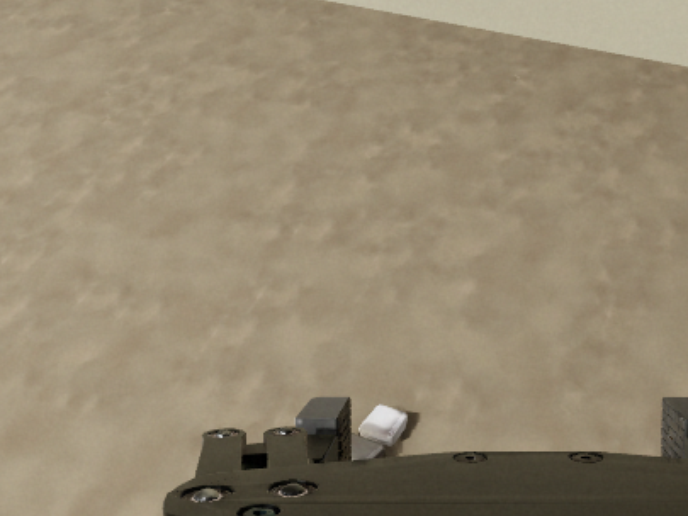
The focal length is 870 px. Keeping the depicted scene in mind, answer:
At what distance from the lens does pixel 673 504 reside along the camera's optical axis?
9.6 centimetres

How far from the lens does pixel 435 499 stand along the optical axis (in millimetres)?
102

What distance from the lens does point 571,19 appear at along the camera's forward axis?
0.59 m

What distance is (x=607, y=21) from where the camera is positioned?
22.82 inches

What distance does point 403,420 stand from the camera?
322 millimetres

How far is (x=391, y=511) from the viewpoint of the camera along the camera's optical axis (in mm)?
99

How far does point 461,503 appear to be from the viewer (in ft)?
0.33

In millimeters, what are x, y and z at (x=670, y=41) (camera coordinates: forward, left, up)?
(566, -221, 147)

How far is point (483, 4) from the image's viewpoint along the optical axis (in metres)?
0.62

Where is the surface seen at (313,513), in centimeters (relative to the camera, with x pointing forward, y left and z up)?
(9.9, 0.3, -2.9)

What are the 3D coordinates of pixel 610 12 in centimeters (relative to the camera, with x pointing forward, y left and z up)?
(57.4, -18.1, 16.8)

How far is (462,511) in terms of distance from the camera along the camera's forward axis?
0.10 m
